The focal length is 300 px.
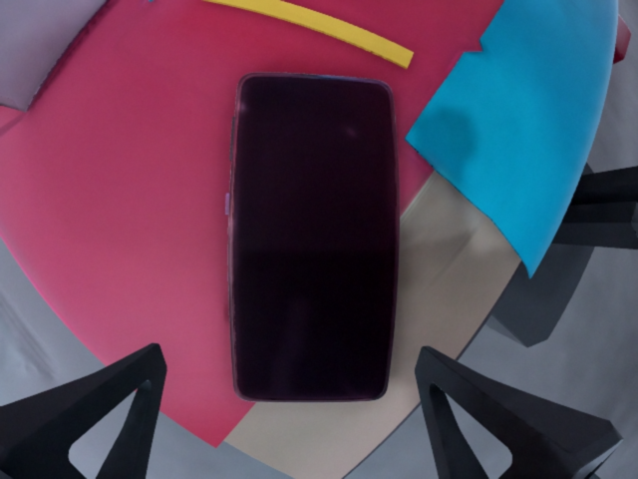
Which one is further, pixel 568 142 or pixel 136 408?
pixel 568 142

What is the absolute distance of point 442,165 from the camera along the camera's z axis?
147 mm

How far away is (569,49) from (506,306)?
68.9 cm

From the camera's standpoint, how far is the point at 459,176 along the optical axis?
148 mm

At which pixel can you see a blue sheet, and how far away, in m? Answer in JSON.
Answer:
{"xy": [549, 53], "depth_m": 0.150}

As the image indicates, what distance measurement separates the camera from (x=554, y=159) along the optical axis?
0.152 metres

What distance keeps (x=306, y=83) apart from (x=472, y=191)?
103mm

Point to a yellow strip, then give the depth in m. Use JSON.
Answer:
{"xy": [371, 41], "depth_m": 0.142}

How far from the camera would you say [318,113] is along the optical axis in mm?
136

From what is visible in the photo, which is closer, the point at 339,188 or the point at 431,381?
the point at 431,381

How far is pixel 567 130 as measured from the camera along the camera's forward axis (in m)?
0.152

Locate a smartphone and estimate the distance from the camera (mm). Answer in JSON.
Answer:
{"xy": [322, 290], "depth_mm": 140}

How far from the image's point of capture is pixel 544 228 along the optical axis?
15.3 centimetres

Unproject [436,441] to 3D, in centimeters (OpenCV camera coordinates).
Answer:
(4.1, 7.1, 8.4)

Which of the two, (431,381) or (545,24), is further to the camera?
(545,24)

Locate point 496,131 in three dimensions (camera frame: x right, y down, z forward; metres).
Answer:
(0.104, -0.063, 0.149)

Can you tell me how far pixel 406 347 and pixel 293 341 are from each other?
6.1 cm

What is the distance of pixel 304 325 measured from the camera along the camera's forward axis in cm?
14.0

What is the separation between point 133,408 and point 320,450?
0.118m

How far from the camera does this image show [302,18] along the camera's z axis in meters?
0.140
